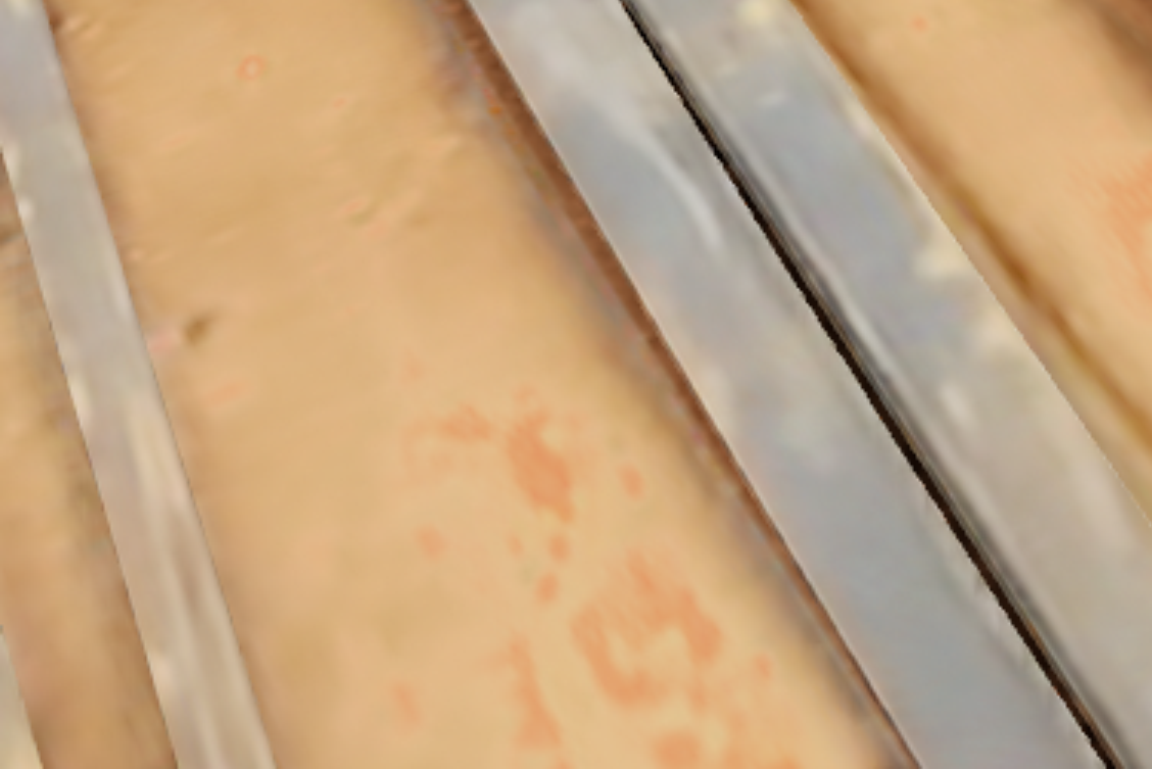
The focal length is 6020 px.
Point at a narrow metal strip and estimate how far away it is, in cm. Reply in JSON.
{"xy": [68, 222], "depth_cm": 143.5}
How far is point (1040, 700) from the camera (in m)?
1.208
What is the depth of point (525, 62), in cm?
144.2
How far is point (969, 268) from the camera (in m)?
1.327
